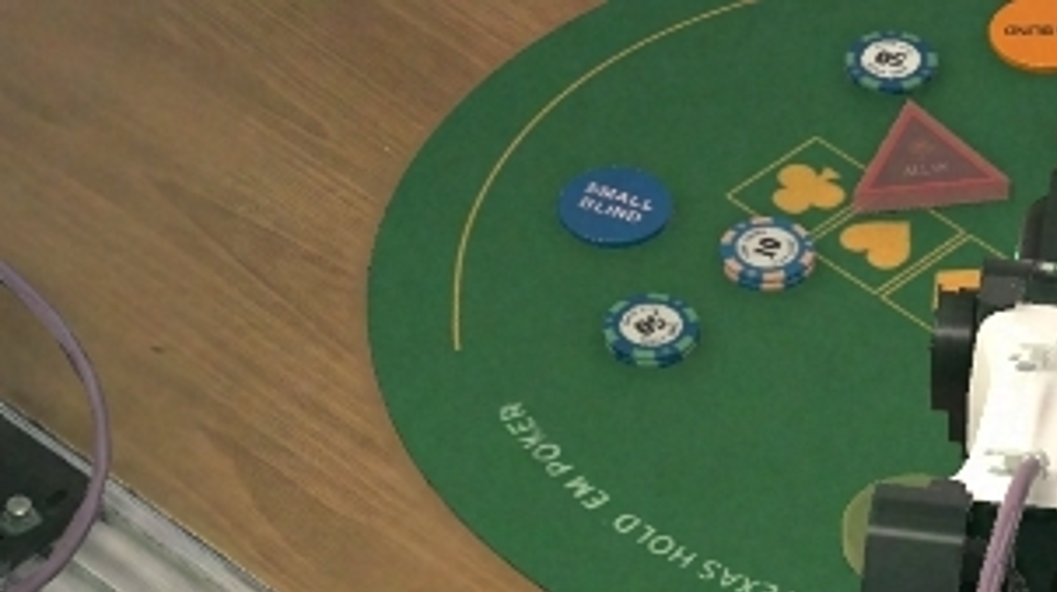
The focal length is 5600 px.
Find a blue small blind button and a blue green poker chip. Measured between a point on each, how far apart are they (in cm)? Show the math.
Blue small blind button: pixel (621, 218), depth: about 235.9 cm
Blue green poker chip: pixel (663, 320), depth: about 231.2 cm
Offset in the image plane: about 5.0 cm
Depth offset = 235.9 - 231.2 = 4.7 cm
Total distance = sqrt(offset in the image plane^2 + depth offset^2) = sqrt(5.0^2 + 4.7^2) = 6.9 cm
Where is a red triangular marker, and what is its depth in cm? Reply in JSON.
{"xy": [911, 180], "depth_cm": 236.9}
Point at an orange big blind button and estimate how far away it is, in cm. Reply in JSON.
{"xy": [1048, 33], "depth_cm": 245.1}
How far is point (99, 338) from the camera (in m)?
2.313
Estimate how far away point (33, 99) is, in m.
2.418
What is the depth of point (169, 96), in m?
2.421
